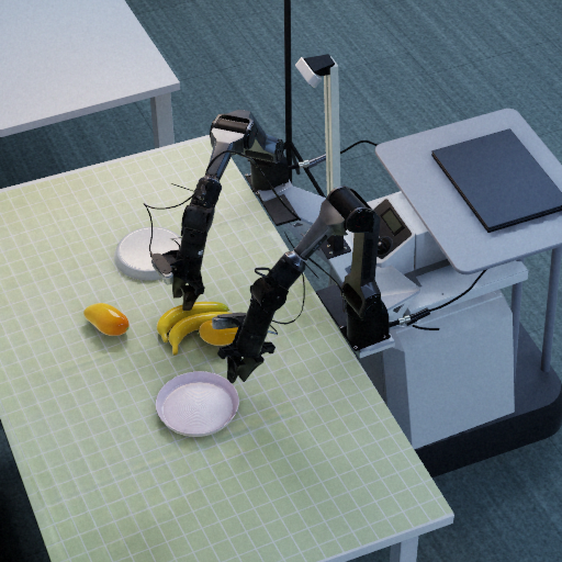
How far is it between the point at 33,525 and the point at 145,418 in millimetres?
885

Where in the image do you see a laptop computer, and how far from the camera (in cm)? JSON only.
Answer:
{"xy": [501, 167], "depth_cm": 359.9}

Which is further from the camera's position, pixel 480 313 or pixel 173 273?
pixel 480 313

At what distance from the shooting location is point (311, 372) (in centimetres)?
320.9

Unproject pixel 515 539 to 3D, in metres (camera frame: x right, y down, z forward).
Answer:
(0.629, 0.694, 3.778)

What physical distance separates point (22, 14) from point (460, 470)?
189.9 cm

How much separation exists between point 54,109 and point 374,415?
1.42 meters

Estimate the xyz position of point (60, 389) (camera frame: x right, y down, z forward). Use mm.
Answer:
(-497, 244, 3182)

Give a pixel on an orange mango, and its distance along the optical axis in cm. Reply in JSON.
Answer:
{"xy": [107, 325], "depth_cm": 326.4}

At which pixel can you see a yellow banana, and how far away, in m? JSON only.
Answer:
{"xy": [166, 318], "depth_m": 3.294}

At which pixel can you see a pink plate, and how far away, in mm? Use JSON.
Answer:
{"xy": [194, 396], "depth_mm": 3156}

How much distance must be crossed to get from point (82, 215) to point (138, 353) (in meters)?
0.53

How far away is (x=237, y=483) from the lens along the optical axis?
298.0 cm

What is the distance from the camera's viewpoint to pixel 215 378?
3.18 metres

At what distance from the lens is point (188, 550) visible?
112.48 inches

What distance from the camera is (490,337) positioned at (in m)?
3.65

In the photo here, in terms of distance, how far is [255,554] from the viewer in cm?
284.7

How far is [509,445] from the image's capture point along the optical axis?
3.90 m

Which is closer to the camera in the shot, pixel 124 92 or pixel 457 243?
pixel 457 243

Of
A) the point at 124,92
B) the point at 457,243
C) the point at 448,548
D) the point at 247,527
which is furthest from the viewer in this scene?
the point at 124,92

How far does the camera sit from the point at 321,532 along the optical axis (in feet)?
9.46
